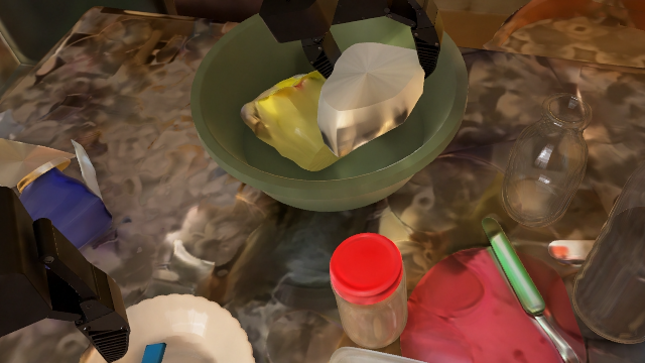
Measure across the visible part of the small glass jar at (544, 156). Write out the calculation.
Real size ≈ 6.8 cm
Opposite edges: (514, 142), (583, 176)
Size in pixels = √((583 − 514)² + (176 − 142)²) = 77 px
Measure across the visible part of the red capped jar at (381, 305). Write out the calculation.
Real size ≈ 5.9 cm
Opposite edges: (340, 318), (406, 299)
Size in pixels = √((406 − 340)² + (318 − 299)²) = 69 px
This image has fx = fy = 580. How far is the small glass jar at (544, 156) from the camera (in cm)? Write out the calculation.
Distance = focal length × real size ÷ size in pixels = 580 × 6.8 ÷ 77 = 51.2 cm
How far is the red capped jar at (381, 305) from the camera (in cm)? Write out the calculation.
Distance = focal length × real size ÷ size in pixels = 580 × 5.9 ÷ 69 = 49.6 cm
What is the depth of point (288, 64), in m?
0.72
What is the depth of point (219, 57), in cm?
65.4
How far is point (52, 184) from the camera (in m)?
0.62
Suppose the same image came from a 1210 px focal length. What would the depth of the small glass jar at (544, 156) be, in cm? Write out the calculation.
Distance = focal length × real size ÷ size in pixels = 1210 × 6.8 ÷ 77 = 106.9 cm
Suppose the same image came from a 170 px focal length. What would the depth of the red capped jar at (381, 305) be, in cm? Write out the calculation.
Distance = focal length × real size ÷ size in pixels = 170 × 5.9 ÷ 69 = 14.5 cm
